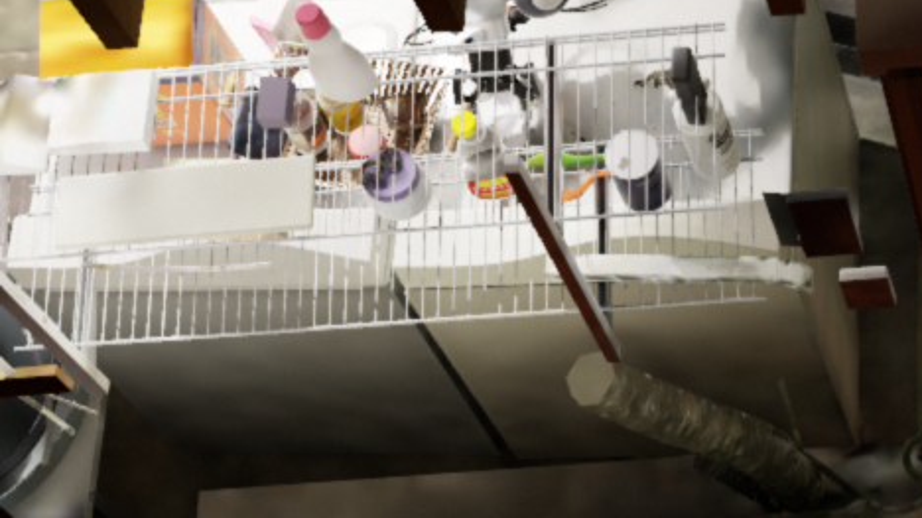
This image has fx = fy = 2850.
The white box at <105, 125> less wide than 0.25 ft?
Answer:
Nope
